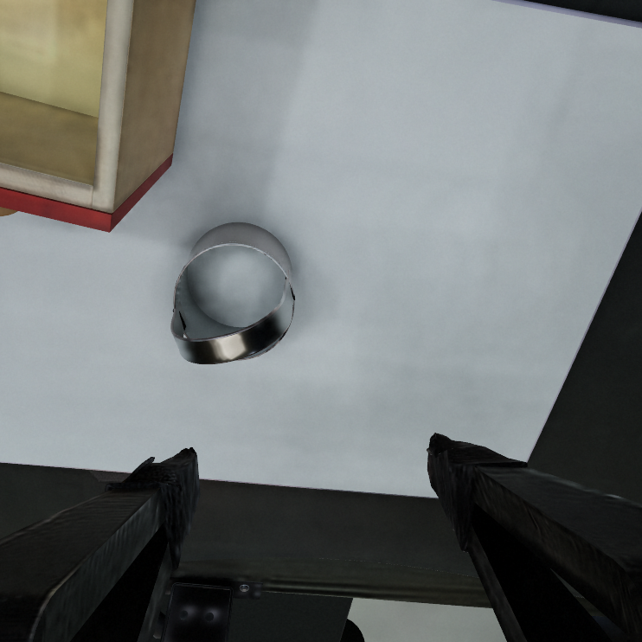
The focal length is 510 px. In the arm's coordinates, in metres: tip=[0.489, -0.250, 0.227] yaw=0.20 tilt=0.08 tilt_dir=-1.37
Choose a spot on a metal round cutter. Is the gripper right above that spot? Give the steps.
Metal round cutter: at (235, 343)
Spot straight below the gripper: (299, 276)
Gap right in the picture: about -0.027 m
Gap up in the picture: about 0.003 m
Picture right, in the arm's axes = (cos(yaw), sin(yaw)) = (cos(0.20), sin(0.20)) = (0.980, 0.199)
Picture up, in the arm's axes = (-sin(yaw), cos(yaw)) = (-0.199, 0.980)
Move = gap right * picture right + gap up * picture up = -0.027 * (0.980, 0.199) + 0.003 * (-0.199, 0.980) = (-0.027, -0.002) m
Goal = tip + move = (0.489, -0.250) + (-0.027, -0.002) = (0.462, -0.252) m
Length of the move = sqrt((-0.027)^2 + (-0.002)^2) = 0.027 m
Lined up (within 0.02 m)? 0.027 >= 0.02, so no
